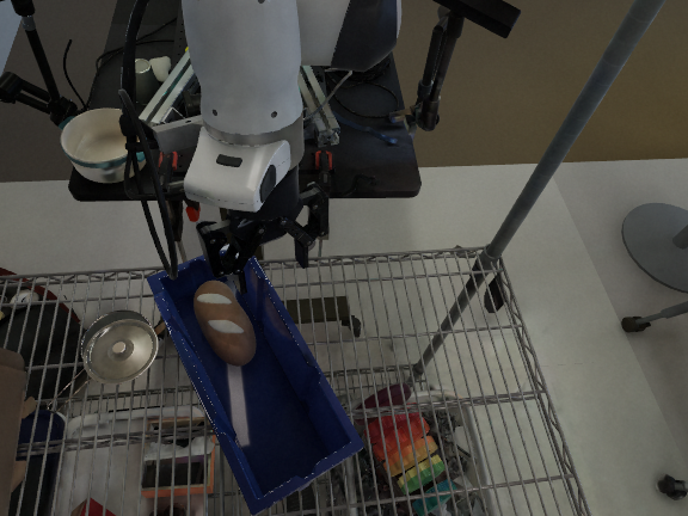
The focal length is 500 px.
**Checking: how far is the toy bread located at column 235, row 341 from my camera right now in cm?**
68.9 cm.

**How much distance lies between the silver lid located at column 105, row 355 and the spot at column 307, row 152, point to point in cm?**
46.8 cm.

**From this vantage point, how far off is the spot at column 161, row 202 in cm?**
37.9 cm.

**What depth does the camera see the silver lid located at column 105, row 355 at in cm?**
68.6 cm.

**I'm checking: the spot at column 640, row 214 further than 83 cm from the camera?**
Yep.

